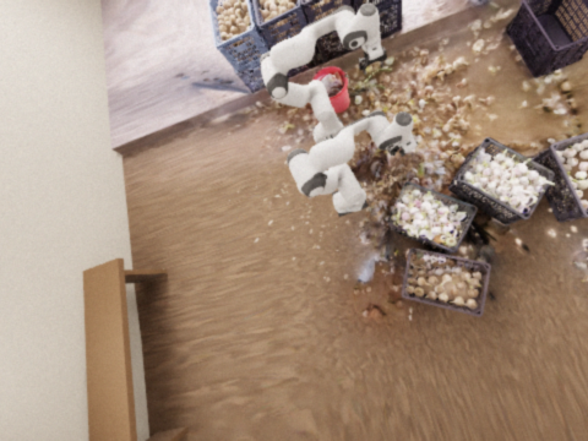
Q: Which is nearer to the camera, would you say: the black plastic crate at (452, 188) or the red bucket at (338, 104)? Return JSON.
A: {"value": "black plastic crate"}
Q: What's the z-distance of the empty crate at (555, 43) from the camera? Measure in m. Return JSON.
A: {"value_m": 1.40}
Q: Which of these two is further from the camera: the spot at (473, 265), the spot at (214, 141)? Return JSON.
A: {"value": "spot at (214, 141)"}
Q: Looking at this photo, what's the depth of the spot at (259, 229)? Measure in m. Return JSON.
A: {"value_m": 2.04}
